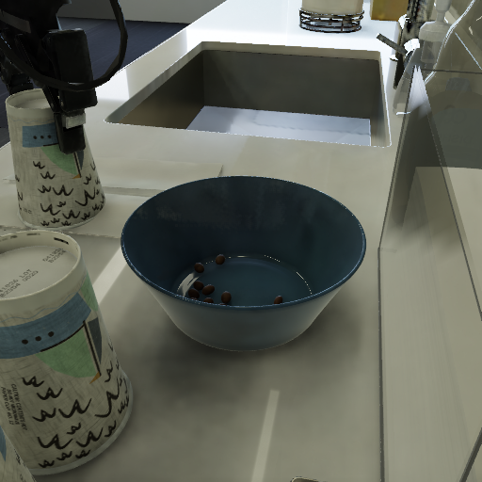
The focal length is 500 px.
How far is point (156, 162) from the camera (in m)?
0.612
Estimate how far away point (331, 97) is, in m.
1.204
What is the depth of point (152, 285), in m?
0.311
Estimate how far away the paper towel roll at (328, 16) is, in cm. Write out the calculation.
True size ≈ 16.3 cm
Edges: (299, 16), (363, 16)
Size in the image = 363 − 299 = 64 px
Distance = focal length × true size / size in the image = 500 × 16.3 / 64 = 127.3 cm
